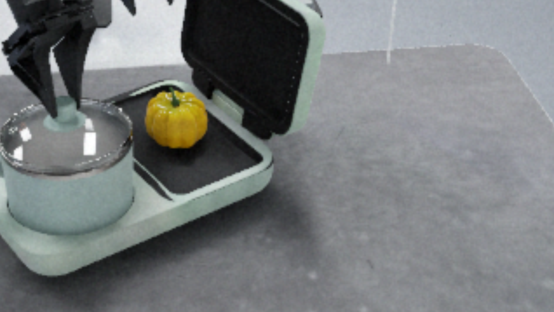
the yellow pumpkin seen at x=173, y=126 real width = 8 cm
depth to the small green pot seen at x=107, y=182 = 125 cm
